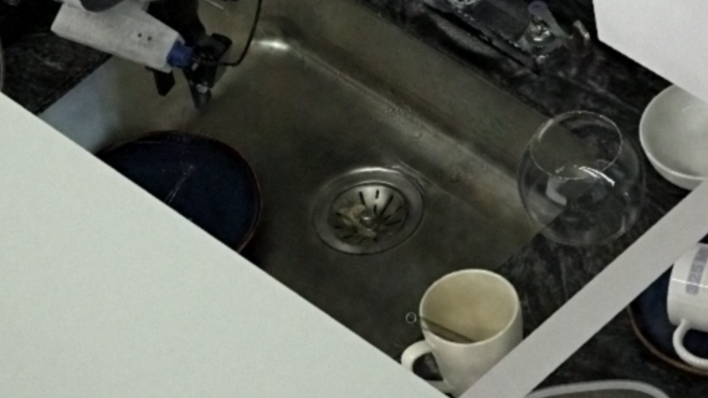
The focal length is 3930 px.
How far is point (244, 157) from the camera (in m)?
4.103
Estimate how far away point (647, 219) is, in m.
3.798
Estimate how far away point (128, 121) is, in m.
4.158
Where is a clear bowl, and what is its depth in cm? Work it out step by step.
Location: (573, 182)
Opposite edges: (581, 111), (581, 247)
Apparent span = 247 − 111 = 136 px
True span ≈ 13.3 cm
Distance from the camera = focal length × true span / apparent span = 3930 × 13.3 / 136 = 384.3 cm
